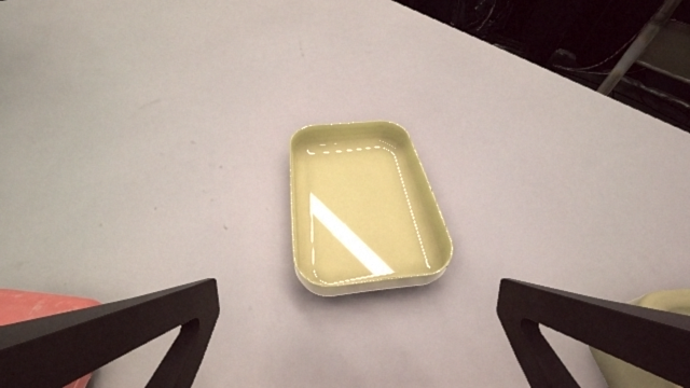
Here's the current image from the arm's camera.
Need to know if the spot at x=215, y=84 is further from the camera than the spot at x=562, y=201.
yes
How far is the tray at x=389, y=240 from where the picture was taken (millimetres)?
around 182mm
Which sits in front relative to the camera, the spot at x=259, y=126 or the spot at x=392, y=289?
the spot at x=392, y=289
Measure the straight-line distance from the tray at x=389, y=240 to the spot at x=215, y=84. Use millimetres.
around 221mm
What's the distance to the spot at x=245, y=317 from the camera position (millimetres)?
around 155mm
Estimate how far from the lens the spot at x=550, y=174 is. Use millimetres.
around 223mm
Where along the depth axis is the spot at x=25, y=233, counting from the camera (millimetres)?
around 182mm
